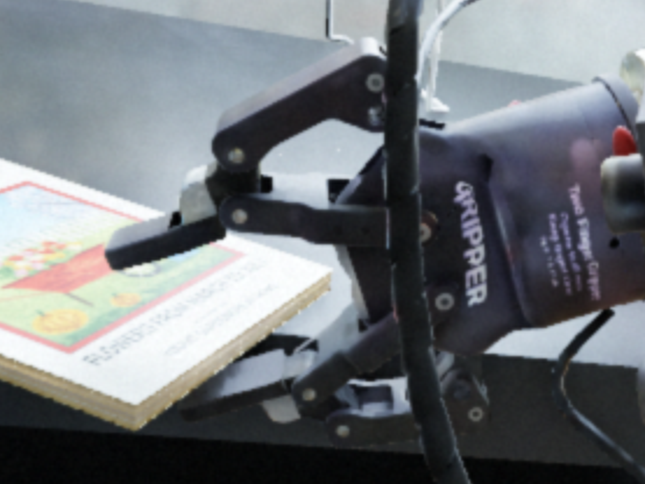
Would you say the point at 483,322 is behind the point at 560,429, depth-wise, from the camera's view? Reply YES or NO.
NO
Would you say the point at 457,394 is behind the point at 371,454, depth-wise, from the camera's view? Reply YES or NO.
NO
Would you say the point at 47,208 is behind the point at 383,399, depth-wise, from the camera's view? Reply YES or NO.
YES
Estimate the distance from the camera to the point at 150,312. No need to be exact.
roughly 37 cm
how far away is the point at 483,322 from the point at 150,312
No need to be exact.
roughly 12 cm
